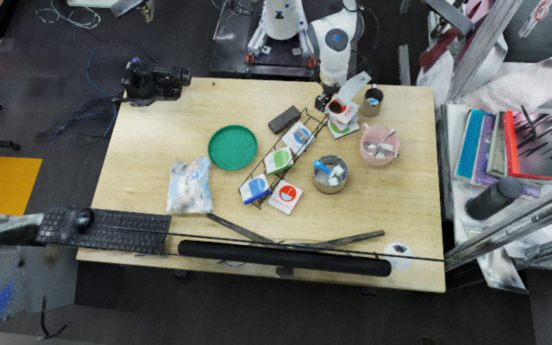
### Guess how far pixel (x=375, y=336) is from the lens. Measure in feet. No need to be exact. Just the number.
6

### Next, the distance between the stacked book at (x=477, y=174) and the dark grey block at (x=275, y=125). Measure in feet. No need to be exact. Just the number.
2

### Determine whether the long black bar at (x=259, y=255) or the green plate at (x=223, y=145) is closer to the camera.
long black bar

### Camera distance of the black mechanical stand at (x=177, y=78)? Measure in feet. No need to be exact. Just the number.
5

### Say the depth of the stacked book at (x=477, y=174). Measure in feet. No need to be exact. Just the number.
4

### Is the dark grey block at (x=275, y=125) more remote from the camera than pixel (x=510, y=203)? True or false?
True.

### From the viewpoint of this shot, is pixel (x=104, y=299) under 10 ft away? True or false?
True.

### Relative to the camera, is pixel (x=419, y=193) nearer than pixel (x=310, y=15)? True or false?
True.

